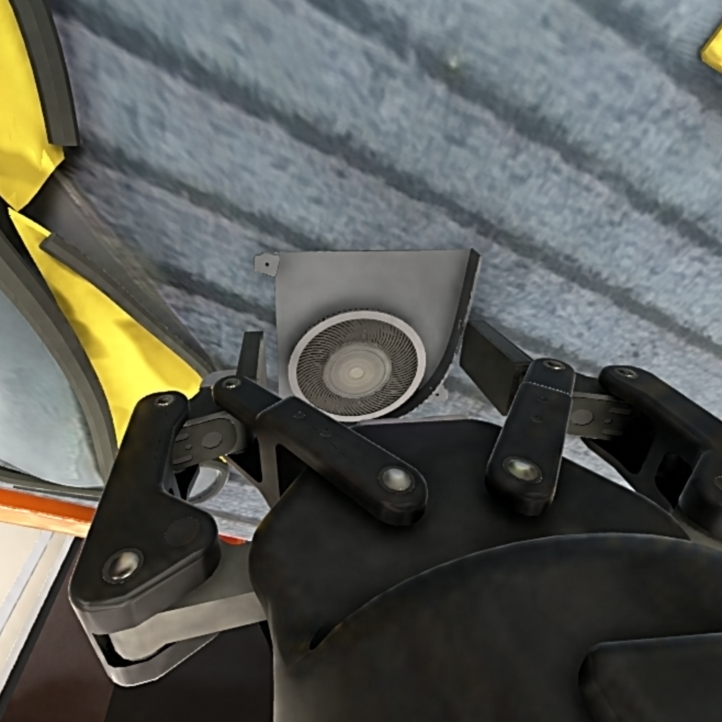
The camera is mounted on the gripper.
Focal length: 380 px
From the camera's point of view, which is nearer: the point at (690,252) or the point at (380,708)?

The point at (380,708).

How far is the grey cooling fan at (374,341) from where the picture was taken?

Around 16.7 cm.

Estimate the true distance between the point at (361,354) and the grey cooling fan at (374,341).

I'd say 0.8 cm.

How far from the camera would you say the point at (257,707) is?

About 128.7 cm.

How long would a straight line from the point at (257,707) to the point at (380,708) be?

Roughly 166.8 cm.

